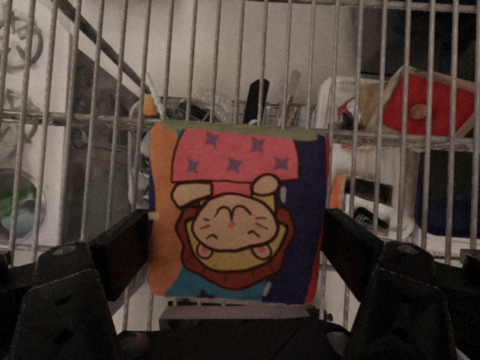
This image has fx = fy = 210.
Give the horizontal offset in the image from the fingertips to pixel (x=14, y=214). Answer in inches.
The left/right displacement of pixel (x=14, y=214) relative to the tool tip is 7.4in left.
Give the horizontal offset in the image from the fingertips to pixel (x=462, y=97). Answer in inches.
The left/right displacement of pixel (x=462, y=97) relative to the tool tip is 13.3in right.
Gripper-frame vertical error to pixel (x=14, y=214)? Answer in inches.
The gripper's vertical error to pixel (x=14, y=214), expressed in its own frame, is 0.7in down.
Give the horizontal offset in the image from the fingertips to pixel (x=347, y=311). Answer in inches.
The left/right displacement of pixel (x=347, y=311) relative to the tool tip is 3.5in right.
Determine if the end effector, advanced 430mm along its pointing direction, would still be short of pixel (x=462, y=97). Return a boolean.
False
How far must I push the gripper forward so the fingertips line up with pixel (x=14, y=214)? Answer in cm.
The remaining forward travel before the fingers are even with pixel (x=14, y=214) is 5.0cm.
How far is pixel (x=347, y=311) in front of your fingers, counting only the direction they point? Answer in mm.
The gripper's remaining advance to be level with pixel (x=347, y=311) is 30mm.
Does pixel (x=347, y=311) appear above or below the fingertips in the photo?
In the photo, pixel (x=347, y=311) is below the fingertips.
